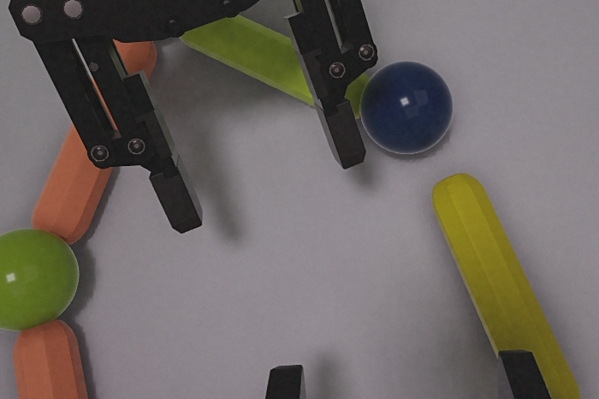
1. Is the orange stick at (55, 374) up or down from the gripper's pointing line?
Down.
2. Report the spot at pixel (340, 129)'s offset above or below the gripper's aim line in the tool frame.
Up: 53 millimetres.
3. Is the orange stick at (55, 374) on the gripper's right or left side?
left
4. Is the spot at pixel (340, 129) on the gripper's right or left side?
left
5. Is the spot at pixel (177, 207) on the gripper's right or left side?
left
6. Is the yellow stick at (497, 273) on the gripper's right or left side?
right
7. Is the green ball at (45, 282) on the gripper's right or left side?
left
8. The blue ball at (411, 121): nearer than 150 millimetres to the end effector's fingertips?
Yes.
